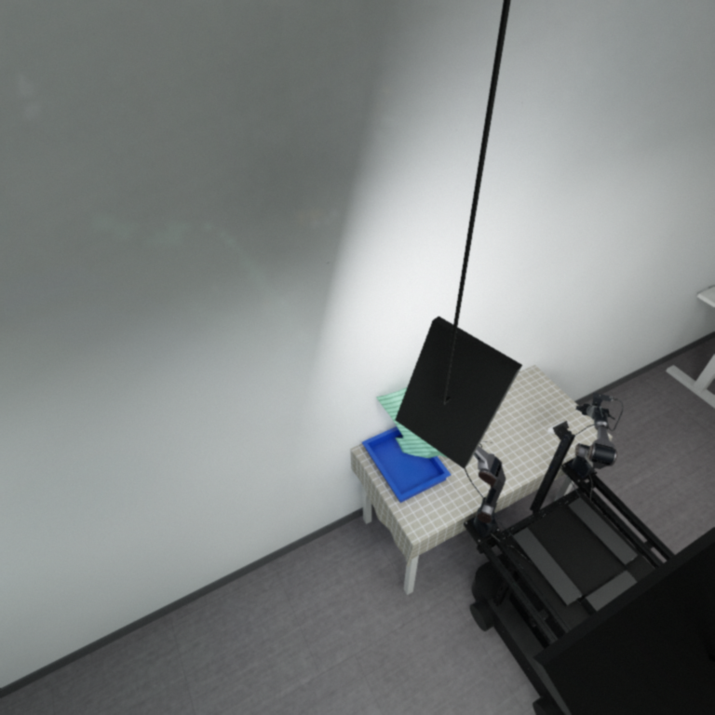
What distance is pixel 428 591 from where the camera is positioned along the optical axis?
282.2 centimetres

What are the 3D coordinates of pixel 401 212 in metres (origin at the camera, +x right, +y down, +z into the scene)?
(0.154, -0.505, 1.778)

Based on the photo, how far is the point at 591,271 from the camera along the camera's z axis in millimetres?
2631

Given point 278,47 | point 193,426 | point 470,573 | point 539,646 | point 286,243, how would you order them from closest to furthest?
point 278,47 < point 286,243 < point 193,426 < point 539,646 < point 470,573

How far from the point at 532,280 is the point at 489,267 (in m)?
0.348

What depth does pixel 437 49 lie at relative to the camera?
145.8cm

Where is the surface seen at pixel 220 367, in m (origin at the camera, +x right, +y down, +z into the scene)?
(-0.494, 0.035, 1.831)

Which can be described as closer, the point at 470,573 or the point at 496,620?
the point at 496,620

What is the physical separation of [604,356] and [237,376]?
8.442ft

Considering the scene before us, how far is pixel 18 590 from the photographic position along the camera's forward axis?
2.077 meters

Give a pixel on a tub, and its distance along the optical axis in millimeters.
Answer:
(399, 477), 2474 millimeters

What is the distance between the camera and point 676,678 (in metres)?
0.732

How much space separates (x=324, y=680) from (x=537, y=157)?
2579 millimetres

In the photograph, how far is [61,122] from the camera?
114.2cm

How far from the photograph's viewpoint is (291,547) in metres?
2.969

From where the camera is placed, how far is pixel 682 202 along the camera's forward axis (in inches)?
103.54

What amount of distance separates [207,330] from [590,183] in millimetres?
1700

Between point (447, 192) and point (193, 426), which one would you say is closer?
point (447, 192)
